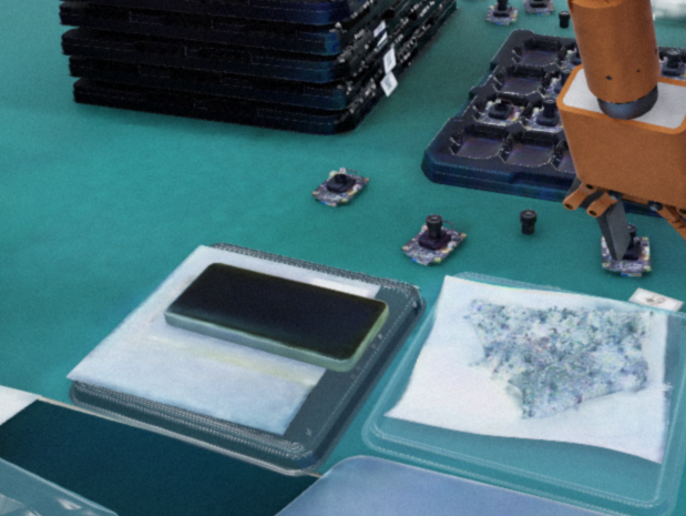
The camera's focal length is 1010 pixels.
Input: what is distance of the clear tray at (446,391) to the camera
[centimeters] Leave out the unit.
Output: 72.3
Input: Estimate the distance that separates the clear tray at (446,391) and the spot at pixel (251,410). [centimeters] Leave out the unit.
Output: 13.9
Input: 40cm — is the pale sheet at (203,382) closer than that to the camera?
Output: Nope
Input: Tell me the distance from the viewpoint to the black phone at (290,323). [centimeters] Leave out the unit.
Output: 76.7
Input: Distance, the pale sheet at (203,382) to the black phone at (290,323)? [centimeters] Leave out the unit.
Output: 8.1
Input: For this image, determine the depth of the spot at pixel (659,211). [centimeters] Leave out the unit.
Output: 68.4
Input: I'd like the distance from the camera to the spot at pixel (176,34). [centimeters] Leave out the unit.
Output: 109.2
